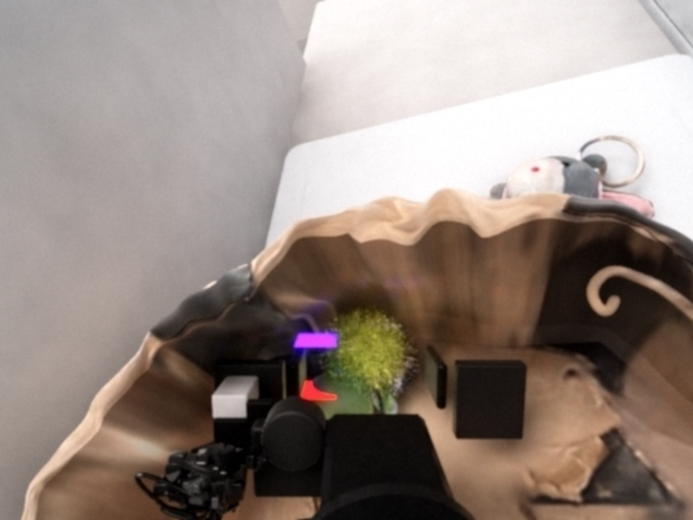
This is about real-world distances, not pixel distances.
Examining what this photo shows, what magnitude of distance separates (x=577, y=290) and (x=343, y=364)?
0.331ft

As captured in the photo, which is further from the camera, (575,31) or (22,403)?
(575,31)

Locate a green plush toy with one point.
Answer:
[363,348]

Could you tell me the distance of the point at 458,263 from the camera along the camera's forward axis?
0.393 feet

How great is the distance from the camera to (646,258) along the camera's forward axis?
0.294ft

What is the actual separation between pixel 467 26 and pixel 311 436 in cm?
41.5

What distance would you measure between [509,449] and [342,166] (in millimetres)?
233

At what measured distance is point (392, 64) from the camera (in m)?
0.386

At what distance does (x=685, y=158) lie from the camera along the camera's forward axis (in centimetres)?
21.5

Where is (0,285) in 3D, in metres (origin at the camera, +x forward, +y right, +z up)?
(0.130, -0.119, -0.009)

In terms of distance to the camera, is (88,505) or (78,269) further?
(78,269)

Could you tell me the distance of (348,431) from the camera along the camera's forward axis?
10.1 centimetres

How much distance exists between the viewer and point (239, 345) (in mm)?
168

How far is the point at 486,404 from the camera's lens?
5.54 inches

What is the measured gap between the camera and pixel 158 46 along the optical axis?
0.217 m

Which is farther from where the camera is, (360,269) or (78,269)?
(78,269)

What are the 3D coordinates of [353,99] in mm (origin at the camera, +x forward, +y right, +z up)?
(375, 8, 161)

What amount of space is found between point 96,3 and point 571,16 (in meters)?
0.363
